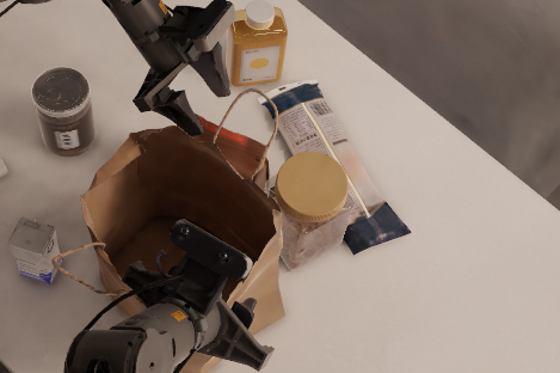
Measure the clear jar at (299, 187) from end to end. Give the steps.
True span ~ 9.5 cm
Edges: (274, 187), (348, 187)
Apparent span = 348 - 274 = 74 px
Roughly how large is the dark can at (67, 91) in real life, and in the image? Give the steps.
True span ~ 7.7 cm
Edges: (31, 91), (90, 91)
Apparent span = 90 - 31 = 59 px
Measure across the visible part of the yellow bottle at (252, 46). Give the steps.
True span ~ 8.8 cm
Edges: (226, 46), (286, 46)
Apparent span = 286 - 226 = 60 px
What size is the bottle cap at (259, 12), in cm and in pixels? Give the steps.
True span ~ 4.3 cm
Edges: (259, 0), (259, 29)
Apparent span = 29 - 0 = 29 px
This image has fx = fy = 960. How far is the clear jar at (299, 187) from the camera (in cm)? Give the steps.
Distance from the camera = focal length * true span / apparent span = 960 * 9.5 / 74 = 123.2 cm
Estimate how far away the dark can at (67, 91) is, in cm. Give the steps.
Distance from the camera = focal length * true span / apparent span = 960 * 7.7 / 59 = 125.3 cm
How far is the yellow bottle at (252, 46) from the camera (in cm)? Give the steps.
Distance from the camera = focal length * true span / apparent span = 960 * 8.8 / 60 = 140.8 cm
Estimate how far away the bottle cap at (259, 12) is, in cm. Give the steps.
Distance from the camera = focal length * true span / apparent span = 960 * 4.3 / 29 = 142.3 cm
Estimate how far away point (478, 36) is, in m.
1.868
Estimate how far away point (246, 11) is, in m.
1.362
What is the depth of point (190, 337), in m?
0.858
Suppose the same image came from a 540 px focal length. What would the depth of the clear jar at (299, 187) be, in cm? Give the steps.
Distance from the camera = focal length * true span / apparent span = 540 * 9.5 / 74 = 69.3 cm
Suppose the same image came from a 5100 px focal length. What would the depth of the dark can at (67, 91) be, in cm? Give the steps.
Distance from the camera = focal length * true span / apparent span = 5100 * 7.7 / 59 = 665.6 cm
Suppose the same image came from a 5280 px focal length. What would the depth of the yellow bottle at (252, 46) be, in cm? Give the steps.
Distance from the camera = focal length * true span / apparent span = 5280 * 8.8 / 60 = 774.4 cm
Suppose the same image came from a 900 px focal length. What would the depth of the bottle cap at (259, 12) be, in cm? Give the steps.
Distance from the camera = focal length * true span / apparent span = 900 * 4.3 / 29 = 133.4 cm
